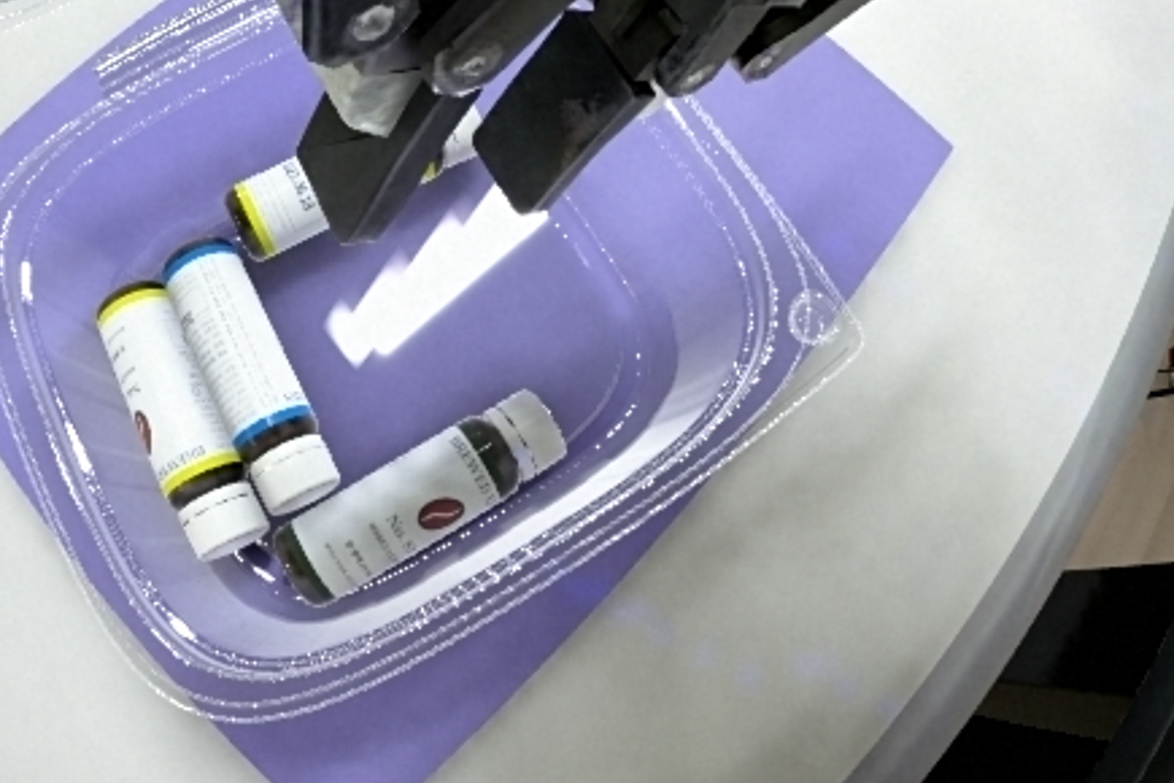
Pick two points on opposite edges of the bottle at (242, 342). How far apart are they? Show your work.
Actual span ≈ 2.3 cm
Opposite edges: (197, 364), (272, 329)
Apparent span = √((272 − 197)² + (364 − 329)²) = 83 px
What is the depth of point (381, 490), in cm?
18.5
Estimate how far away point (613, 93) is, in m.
0.12
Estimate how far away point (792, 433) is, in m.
0.22
